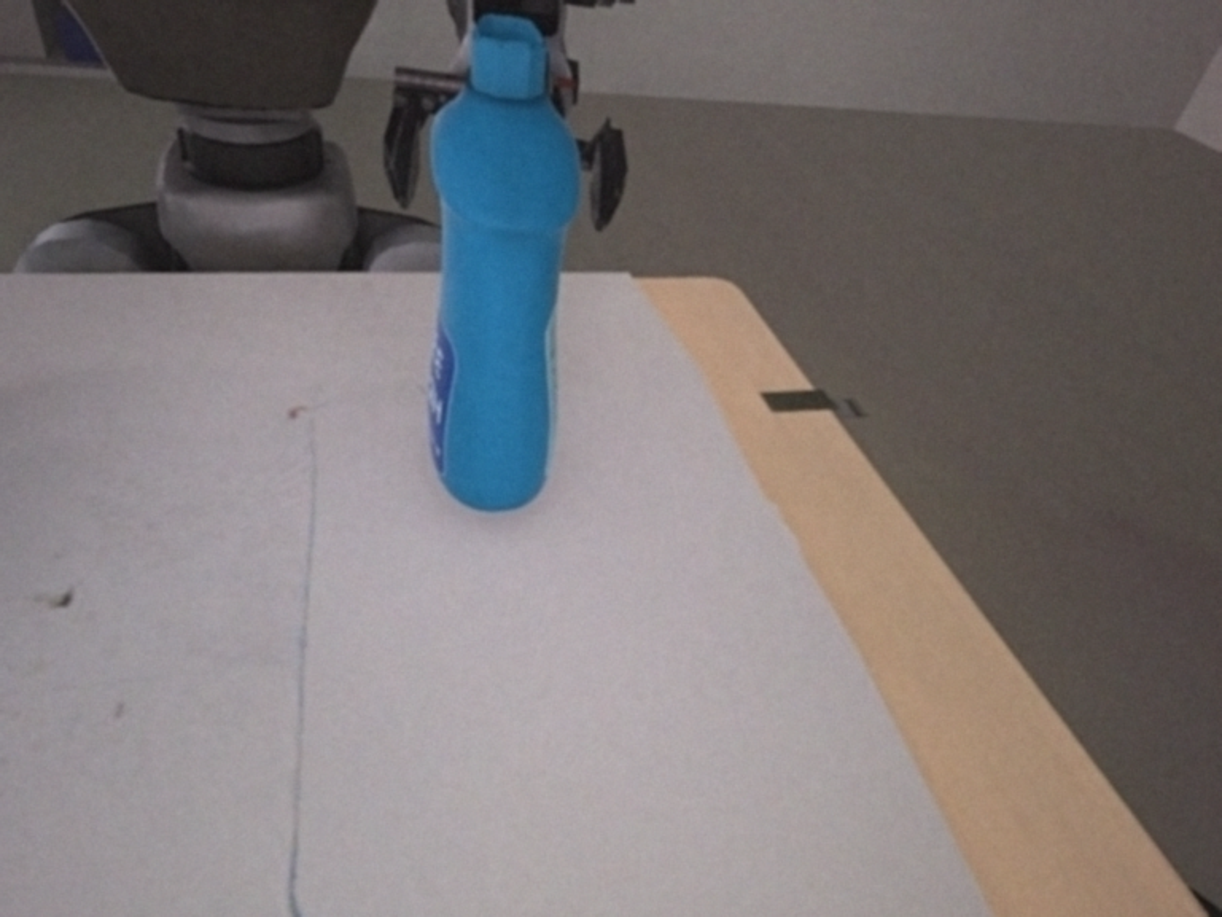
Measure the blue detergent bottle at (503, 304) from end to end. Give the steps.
Actual size: about 19.4 cm
Edge pixels: (501, 510), (507, 16)
Size in the image = sqrt((507 - 501)^2 + (510 - 16)^2) = 494 px
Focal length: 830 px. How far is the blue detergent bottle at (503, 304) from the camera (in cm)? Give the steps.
Distance = focal length * actual size / size in the image = 830 * 19.4 / 494 = 32.6 cm
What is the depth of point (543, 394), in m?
0.339
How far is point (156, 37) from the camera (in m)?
0.475
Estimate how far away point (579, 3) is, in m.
0.399
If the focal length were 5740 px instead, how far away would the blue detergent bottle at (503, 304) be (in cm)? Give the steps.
Distance = focal length * actual size / size in the image = 5740 * 19.4 / 494 = 225.4 cm
